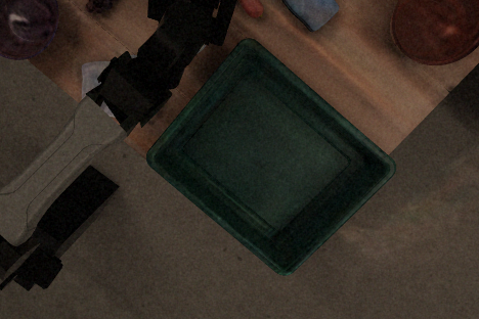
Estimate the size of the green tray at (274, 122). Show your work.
Real size ≈ 33.4 cm
Edges: (194, 96), (344, 223)
Size in pixels = √((344 - 194)² + (223 - 96)²) = 197 px
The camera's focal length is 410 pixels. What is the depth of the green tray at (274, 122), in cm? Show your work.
Depth = focal length · real size / size in pixels = 410 · 33.4 / 197 = 69.5 cm
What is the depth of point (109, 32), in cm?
76.3
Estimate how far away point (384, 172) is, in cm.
67.6
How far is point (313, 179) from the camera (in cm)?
75.6
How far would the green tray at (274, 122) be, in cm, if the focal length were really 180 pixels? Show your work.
Depth = focal length · real size / size in pixels = 180 · 33.4 / 197 = 30.5 cm
